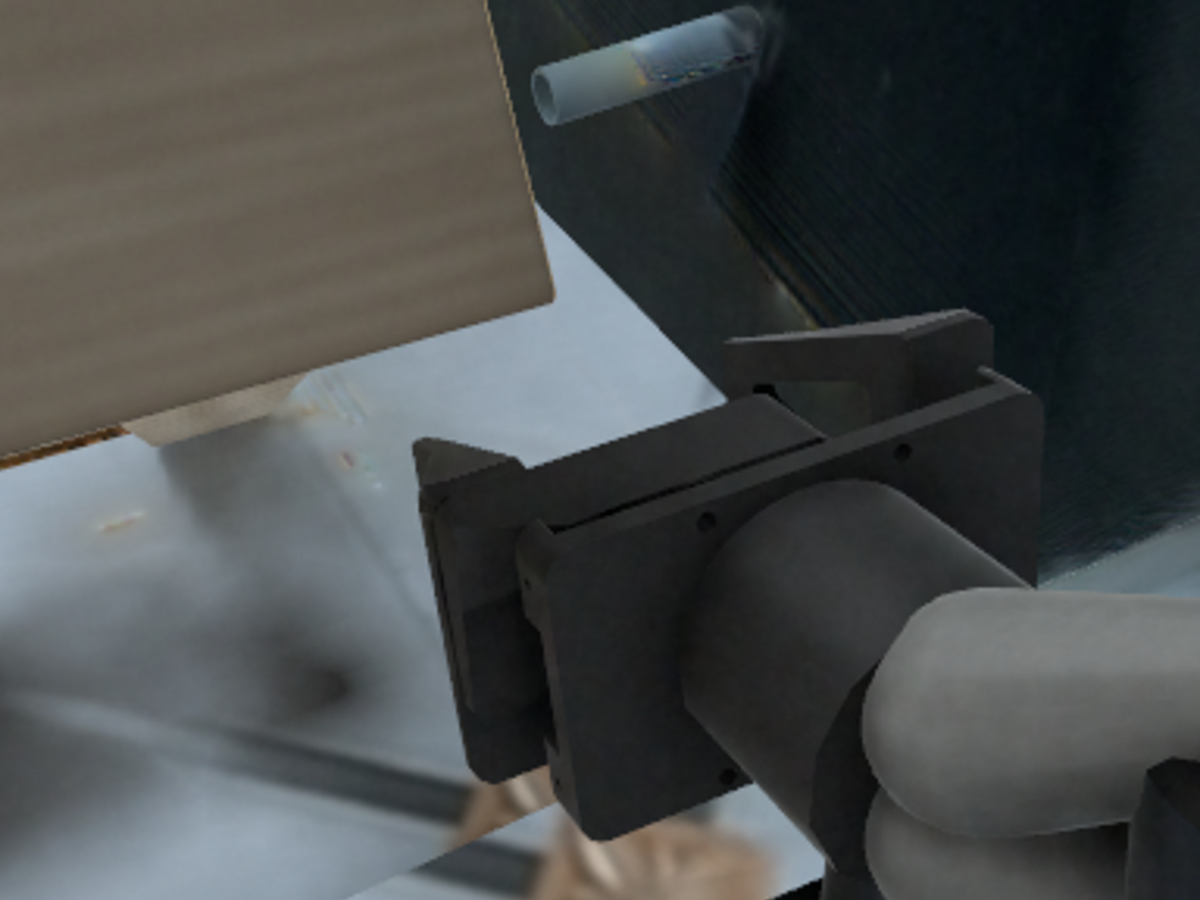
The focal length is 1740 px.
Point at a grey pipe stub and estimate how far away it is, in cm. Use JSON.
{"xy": [598, 70], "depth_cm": 63.5}
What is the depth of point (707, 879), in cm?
53.3
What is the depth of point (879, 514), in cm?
29.7
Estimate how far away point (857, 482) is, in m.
0.309
